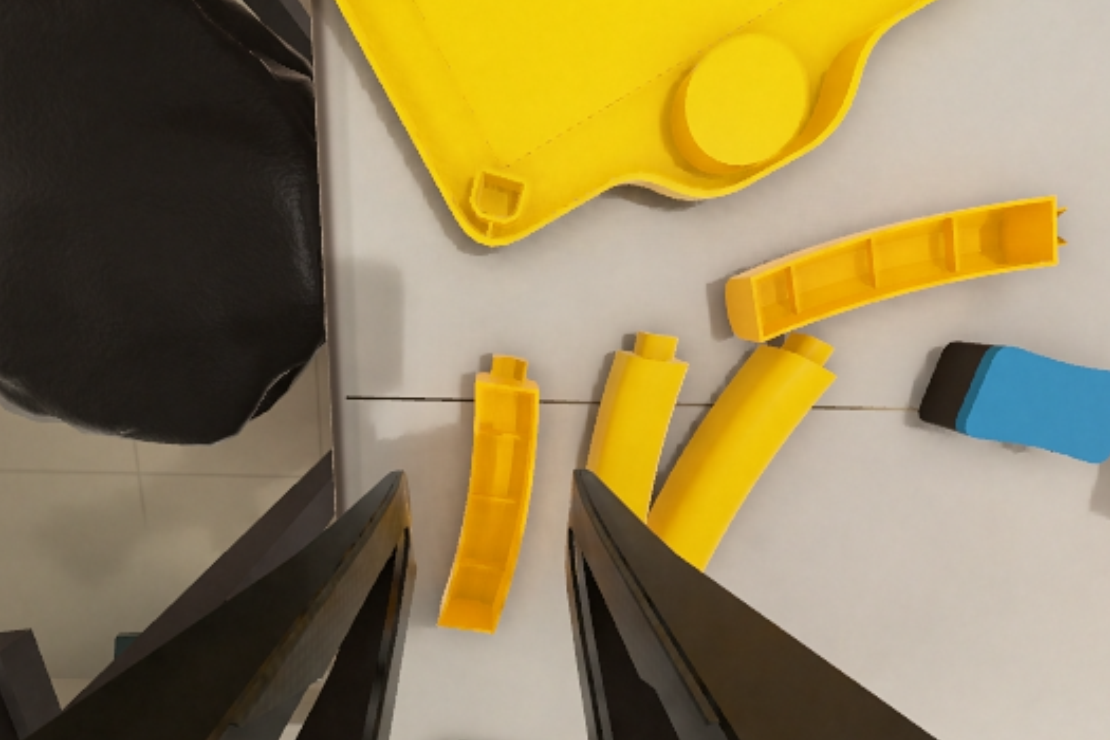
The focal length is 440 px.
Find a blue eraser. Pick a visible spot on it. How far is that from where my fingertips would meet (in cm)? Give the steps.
Where the fingertips would meet: at (486, 497), depth ≈ 9.7 cm
Blue eraser: at (1026, 396), depth ≈ 13.6 cm
Ahead = object depth - fingertip depth = 13.6 - 9.7 = 3.9 cm
Right of the fingertips ≈ 16.7 cm
Down from the fingertips ≈ -2.0 cm
Total distance = √(ahead² + right² + down²) = √(3.9² + 16.7² + (-2.0)²) = 17.3 cm
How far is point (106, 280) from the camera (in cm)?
33.1
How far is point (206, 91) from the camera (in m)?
0.319
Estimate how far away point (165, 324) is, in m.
0.339
